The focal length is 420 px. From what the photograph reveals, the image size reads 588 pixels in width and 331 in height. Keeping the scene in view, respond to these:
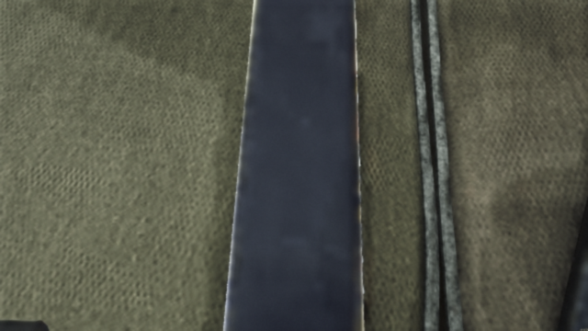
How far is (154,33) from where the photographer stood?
10.31 inches

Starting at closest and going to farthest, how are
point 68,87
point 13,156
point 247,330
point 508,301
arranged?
point 247,330 < point 508,301 < point 13,156 < point 68,87

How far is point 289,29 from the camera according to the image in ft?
0.617

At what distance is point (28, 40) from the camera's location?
0.847ft

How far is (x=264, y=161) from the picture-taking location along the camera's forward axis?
0.163 m

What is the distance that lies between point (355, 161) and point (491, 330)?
0.096 meters

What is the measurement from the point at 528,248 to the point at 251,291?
0.135 meters

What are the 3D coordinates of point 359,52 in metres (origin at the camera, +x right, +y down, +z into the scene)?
(0.040, -0.069, 0.260)

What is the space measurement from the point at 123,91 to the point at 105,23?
5.9 cm

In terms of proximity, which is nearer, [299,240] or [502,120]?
[299,240]

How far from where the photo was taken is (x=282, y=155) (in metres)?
0.164

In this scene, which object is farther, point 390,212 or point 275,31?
point 390,212

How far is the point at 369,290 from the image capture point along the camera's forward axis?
18.7cm

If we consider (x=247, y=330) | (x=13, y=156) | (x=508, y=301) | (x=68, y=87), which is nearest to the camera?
(x=247, y=330)

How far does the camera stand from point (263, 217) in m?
0.154

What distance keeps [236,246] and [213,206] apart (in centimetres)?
5.5

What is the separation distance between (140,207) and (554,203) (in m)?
0.201

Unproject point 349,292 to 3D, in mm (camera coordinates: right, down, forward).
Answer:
(19, 44, 145)

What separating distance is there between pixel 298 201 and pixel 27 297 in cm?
12.6

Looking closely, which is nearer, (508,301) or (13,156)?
(508,301)

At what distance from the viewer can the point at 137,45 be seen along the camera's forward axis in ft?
0.843

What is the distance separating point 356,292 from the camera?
5.74 inches

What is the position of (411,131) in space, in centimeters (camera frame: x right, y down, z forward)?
(6.6, -1.9, 23.8)
